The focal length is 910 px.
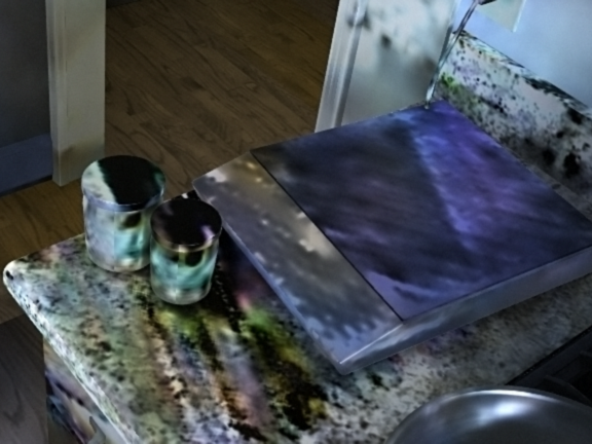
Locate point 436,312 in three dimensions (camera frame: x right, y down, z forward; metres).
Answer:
(0.134, 0.087, 0.880)

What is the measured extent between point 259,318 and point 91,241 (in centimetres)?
18.6

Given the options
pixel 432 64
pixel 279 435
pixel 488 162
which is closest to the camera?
pixel 279 435

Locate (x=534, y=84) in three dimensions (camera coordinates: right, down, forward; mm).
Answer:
(295, -170, 1139)

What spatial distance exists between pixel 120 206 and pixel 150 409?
7.68 inches

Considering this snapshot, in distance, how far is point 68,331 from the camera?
864mm

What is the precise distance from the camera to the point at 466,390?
2.548 ft

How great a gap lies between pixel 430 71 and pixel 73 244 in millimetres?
580

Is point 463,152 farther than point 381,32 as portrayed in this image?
No

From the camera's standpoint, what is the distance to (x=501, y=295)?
0.933 m

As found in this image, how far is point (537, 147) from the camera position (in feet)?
3.838

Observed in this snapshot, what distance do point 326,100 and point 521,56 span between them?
366 millimetres

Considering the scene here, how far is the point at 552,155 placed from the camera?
1.156m

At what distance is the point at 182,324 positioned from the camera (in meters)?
0.891

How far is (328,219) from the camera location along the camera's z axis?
95.2cm

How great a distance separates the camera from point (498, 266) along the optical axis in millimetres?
934

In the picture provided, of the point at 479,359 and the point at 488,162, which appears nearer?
the point at 479,359
